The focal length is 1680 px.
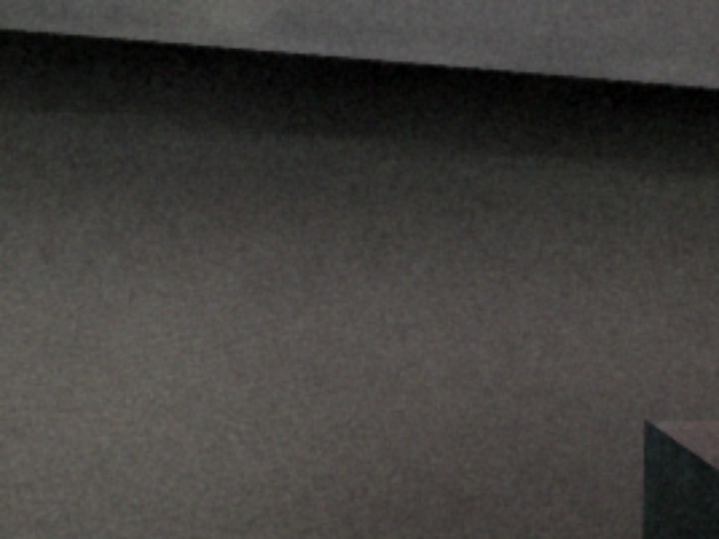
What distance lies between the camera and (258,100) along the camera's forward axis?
0.38 m

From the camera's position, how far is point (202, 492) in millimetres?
308

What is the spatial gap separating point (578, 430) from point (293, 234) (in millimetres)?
74

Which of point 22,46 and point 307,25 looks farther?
point 22,46

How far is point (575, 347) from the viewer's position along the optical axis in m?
0.33

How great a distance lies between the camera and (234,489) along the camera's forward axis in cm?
30.9

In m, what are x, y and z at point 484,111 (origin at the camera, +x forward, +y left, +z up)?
(0.381, -0.028, 0.035)

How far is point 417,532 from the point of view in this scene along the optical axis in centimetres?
30.3

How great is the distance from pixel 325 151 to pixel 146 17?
5.0cm

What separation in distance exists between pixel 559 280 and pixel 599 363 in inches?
0.89

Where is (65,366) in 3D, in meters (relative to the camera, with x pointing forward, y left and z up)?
(0.328, 0.058, -0.019)

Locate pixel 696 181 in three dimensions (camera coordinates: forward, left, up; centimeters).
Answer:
(36.7, -7.1, 1.9)

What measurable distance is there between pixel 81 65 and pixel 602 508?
0.16 meters

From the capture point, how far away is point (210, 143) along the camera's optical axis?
37.2 cm

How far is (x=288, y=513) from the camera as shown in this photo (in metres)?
0.30

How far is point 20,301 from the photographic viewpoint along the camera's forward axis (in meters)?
0.34

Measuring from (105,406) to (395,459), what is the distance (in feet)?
0.18

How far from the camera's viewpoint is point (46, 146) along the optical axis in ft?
1.22

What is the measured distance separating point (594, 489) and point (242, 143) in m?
0.11
